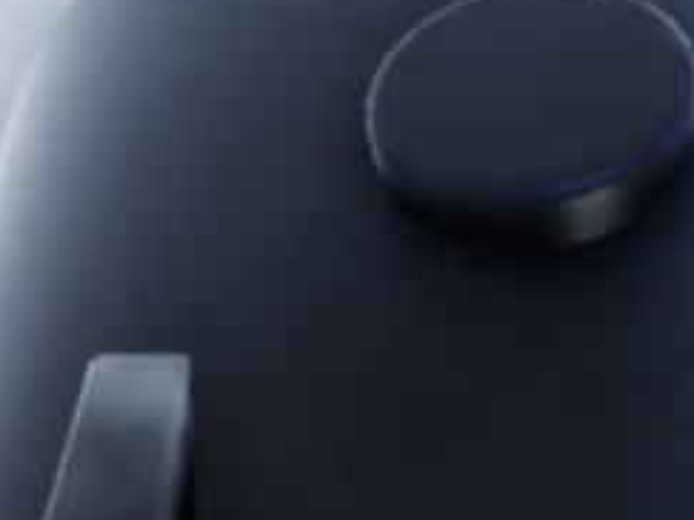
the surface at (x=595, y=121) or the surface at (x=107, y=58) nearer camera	The surface at (x=595, y=121).
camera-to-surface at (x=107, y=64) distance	9 in.
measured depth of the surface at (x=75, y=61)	9 in.
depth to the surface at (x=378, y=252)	7 in.
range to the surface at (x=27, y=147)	9 in.
